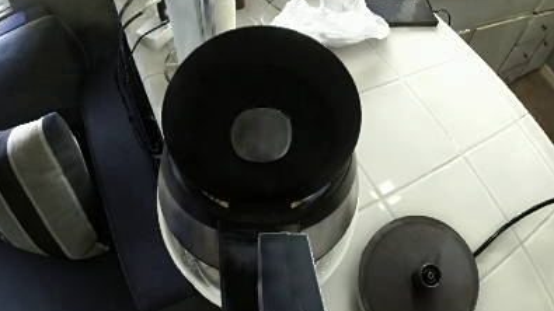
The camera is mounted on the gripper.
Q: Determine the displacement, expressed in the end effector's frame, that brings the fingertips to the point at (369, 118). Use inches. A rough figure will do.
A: right 7, then down 4, then forward 15
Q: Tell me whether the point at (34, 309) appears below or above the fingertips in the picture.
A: Below.
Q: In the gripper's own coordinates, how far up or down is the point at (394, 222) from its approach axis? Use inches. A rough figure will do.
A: down 6
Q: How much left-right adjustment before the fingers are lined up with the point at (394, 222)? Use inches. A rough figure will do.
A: right 6
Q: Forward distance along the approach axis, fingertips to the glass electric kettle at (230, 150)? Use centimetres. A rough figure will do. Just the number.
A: 7
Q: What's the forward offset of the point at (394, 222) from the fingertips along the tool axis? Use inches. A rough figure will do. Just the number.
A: 9
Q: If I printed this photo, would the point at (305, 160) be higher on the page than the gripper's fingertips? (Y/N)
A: Y.
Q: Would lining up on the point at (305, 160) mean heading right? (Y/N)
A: Y.
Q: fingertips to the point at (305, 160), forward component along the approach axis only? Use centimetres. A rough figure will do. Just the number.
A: 7
